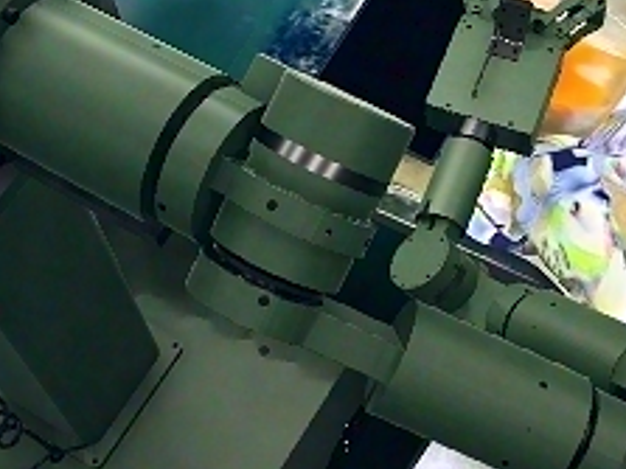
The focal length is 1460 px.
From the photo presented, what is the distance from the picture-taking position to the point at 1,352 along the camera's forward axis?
151.6 cm

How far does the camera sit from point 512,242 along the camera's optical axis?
4.402 feet

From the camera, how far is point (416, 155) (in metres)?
1.399

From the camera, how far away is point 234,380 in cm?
176.2

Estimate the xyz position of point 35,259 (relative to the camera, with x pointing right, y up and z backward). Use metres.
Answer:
(-0.259, -0.023, -1.372)

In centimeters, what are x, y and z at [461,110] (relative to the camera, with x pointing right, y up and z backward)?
(12.2, 10.1, -119.2)

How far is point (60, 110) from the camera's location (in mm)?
898

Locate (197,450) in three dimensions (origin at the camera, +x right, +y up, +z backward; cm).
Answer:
(-13.4, -25.1, -172.9)

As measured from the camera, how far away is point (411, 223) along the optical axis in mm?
1388

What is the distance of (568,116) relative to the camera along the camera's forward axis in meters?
1.419

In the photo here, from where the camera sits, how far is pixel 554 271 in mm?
1304

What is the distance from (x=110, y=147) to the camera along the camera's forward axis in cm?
88.8
